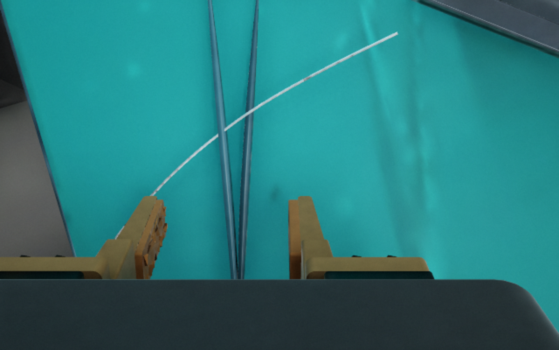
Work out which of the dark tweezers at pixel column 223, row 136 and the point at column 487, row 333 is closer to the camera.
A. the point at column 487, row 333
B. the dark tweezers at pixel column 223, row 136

A. the point at column 487, row 333

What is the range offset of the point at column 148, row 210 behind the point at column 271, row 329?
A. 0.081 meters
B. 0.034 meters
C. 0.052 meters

A. 0.081 meters

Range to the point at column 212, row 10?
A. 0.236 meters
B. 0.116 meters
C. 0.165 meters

A. 0.236 meters

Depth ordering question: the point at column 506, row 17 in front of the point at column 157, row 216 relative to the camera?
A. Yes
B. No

B. No

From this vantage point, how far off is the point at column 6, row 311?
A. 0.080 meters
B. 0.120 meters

B. 0.120 meters

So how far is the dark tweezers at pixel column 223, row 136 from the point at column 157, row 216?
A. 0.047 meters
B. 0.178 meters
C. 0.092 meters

A. 0.047 meters

